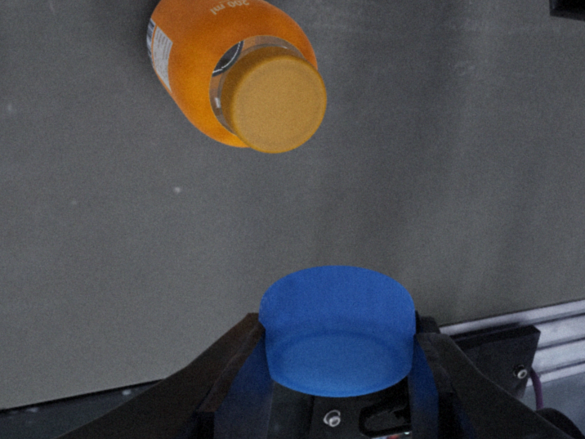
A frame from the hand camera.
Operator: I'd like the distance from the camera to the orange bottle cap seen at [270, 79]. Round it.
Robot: 24 centimetres
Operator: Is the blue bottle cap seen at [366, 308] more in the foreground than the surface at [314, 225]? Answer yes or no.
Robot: yes
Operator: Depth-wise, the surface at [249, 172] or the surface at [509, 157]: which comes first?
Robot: the surface at [249, 172]
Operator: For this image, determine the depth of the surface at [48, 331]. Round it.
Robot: 39 centimetres
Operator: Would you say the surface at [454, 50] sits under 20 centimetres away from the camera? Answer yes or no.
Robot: no
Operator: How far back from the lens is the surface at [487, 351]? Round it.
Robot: 52 centimetres
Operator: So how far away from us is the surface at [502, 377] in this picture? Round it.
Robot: 54 centimetres
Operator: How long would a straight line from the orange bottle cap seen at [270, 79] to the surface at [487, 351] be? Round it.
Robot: 36 centimetres
